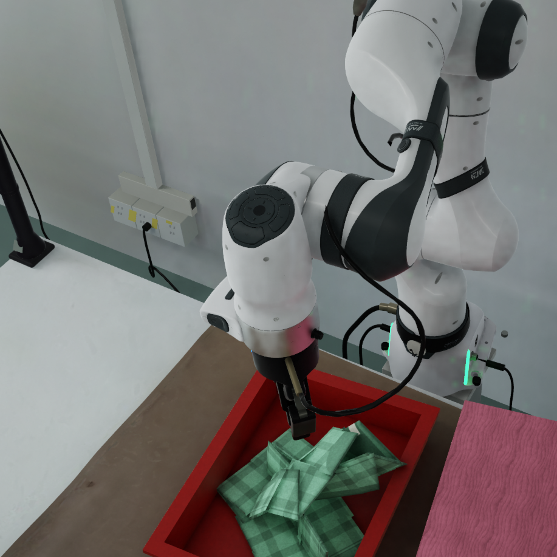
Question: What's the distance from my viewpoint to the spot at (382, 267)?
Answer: 3.2 feet

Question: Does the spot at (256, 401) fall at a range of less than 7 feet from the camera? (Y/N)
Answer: Y

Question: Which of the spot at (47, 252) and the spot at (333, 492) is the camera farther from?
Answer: The spot at (47, 252)

